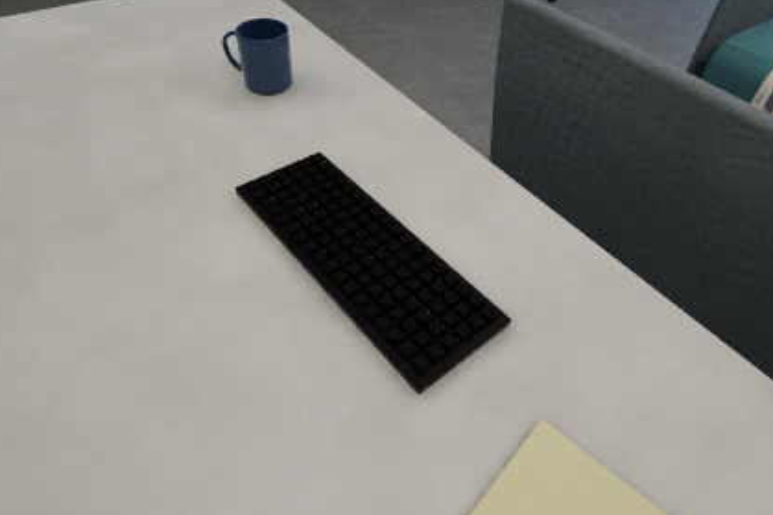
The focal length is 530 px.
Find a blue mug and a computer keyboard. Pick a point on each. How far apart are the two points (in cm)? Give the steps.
Blue mug: pixel (259, 72), depth ≈ 82.7 cm
Computer keyboard: pixel (310, 209), depth ≈ 65.0 cm
Gap in the image plane ≈ 24.4 cm
Depth gap = 82.7 − 65.0 = 17.7 cm
Straight-line distance = √(gap in the image plane² + depth gap²) = √(24.4² + 17.7²) = 30.1 cm
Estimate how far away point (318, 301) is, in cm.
57.7
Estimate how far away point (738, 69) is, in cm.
79.5
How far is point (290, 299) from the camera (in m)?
0.58
